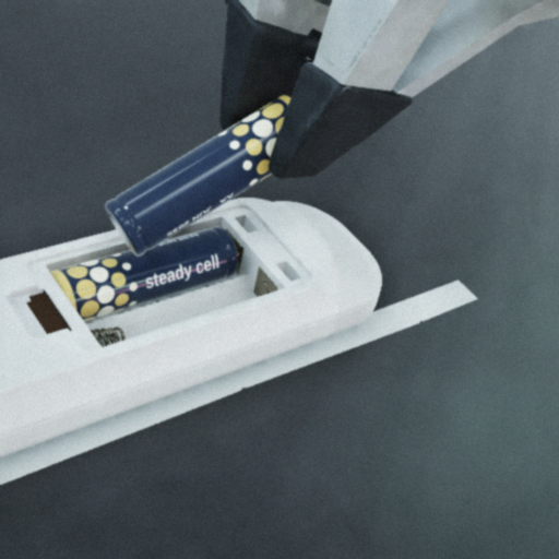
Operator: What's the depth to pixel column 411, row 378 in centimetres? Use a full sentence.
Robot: From the lens, pixel column 411, row 378 is about 28.2 centimetres away.
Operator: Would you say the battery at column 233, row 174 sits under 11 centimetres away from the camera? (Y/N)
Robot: N
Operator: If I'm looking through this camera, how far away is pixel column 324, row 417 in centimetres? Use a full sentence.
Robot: Relative to the camera, pixel column 324, row 417 sits at a depth of 26.7 centimetres.
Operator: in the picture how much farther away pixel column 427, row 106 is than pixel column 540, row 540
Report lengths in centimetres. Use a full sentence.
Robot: Relative to the camera, pixel column 427, row 106 is deeper than pixel column 540, row 540 by 13.9 centimetres.
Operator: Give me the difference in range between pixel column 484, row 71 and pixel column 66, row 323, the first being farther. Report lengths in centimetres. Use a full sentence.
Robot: The extra depth of pixel column 484, row 71 over pixel column 66, row 323 is 16.4 centimetres.
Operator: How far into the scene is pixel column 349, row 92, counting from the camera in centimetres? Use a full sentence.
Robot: The range from the camera to pixel column 349, row 92 is 22.0 centimetres.
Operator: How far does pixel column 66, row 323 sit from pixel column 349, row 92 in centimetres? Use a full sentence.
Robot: Pixel column 349, row 92 and pixel column 66, row 323 sit about 8.7 centimetres from each other.
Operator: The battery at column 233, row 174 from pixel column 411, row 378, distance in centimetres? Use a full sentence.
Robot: The direct distance between the battery at column 233, row 174 and pixel column 411, row 378 works out to 7.9 centimetres.
